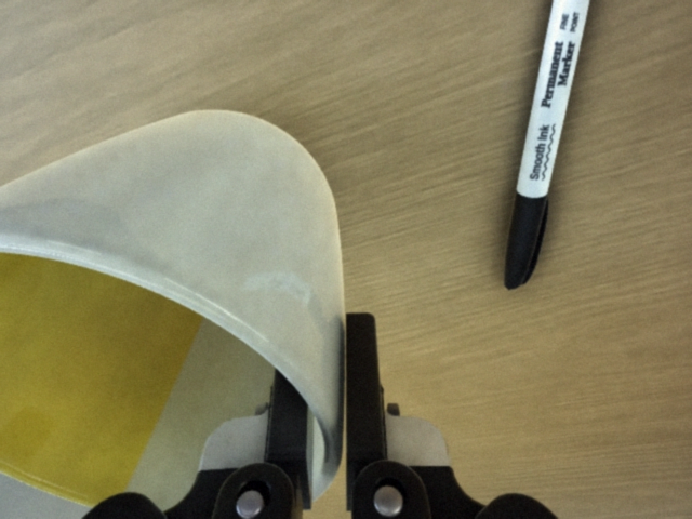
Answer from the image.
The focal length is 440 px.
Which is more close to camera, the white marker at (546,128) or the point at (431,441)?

the point at (431,441)

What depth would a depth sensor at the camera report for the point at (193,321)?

approximately 165 mm

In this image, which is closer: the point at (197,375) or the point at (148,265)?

the point at (148,265)

